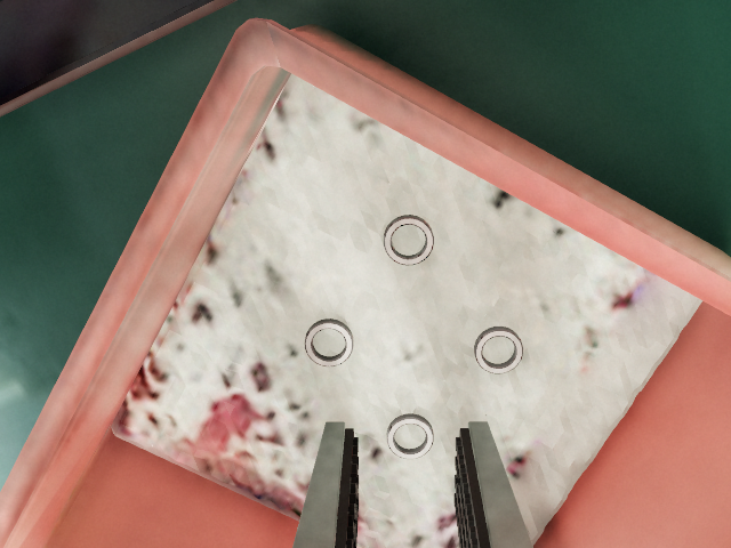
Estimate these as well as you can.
Camera-to-point (568, 324) range? -> I'd say 212 mm.
What's the range from the camera to the ring located at (517, 355)? -> 210 mm, roughly.
Along the viewing direction, how far away is point (449, 517)? -> Estimated at 228 mm.
Which of point (82, 46) and point (375, 377) is at the greater distance from the camera? -> Point (375, 377), by depth.
